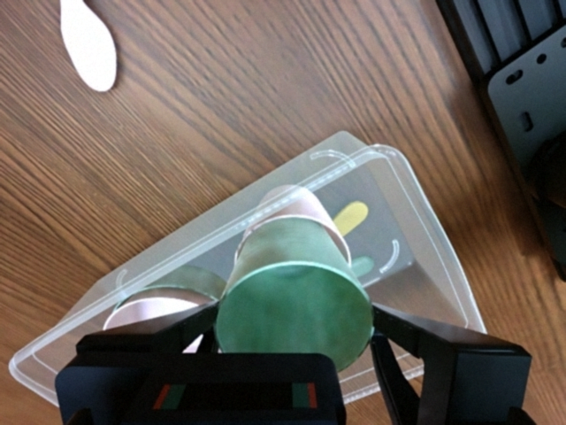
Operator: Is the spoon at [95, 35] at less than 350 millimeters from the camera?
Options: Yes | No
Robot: Yes
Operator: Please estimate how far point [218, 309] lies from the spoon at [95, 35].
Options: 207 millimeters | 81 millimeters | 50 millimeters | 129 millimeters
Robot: 207 millimeters
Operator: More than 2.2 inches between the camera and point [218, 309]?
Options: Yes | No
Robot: Yes
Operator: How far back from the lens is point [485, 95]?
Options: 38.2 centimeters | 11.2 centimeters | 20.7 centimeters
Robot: 20.7 centimeters
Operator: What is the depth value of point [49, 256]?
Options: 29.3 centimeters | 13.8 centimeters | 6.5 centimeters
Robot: 29.3 centimeters
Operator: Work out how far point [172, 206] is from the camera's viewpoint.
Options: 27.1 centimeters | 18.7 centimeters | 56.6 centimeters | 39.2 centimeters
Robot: 27.1 centimeters
